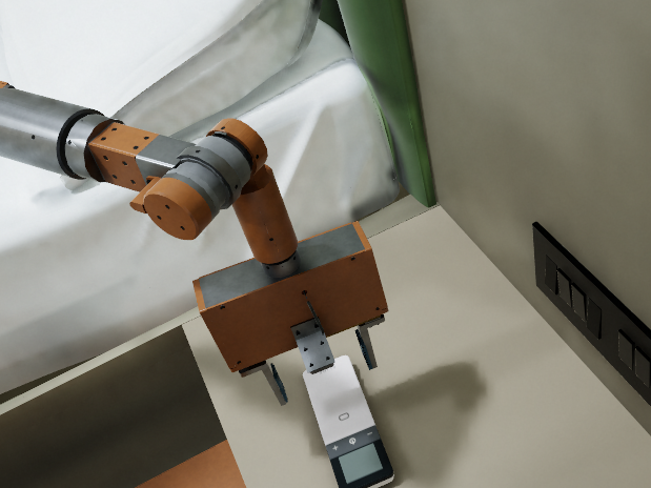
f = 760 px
<question>please estimate depth for point (577, 399)
Answer in m. Tell me briefly.</question>
<answer>Somewhere near 0.781 metres.</answer>
<question>What's the range from the camera to point (615, 243) in m? Answer in a sentence.</question>
<answer>I'd estimate 0.632 metres.</answer>
<question>What depth does the camera see the white pillow @ (186, 38) at in m? Answer in a sentence.</question>
<answer>Its depth is about 0.896 metres.</answer>
